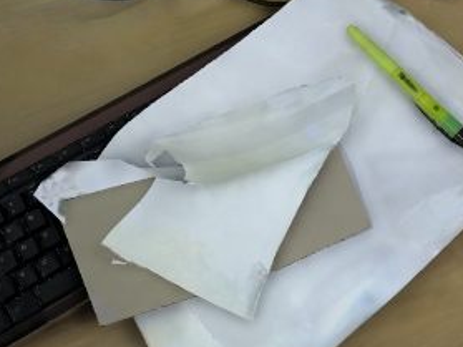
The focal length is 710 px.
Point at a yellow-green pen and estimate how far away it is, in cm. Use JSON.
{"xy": [400, 73], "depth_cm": 56.7}
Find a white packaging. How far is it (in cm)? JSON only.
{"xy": [311, 45], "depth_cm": 59.3}
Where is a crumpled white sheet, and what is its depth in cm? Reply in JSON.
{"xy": [186, 218], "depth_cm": 53.1}
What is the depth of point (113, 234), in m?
0.539
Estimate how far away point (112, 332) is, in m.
0.548
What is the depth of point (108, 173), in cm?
56.0
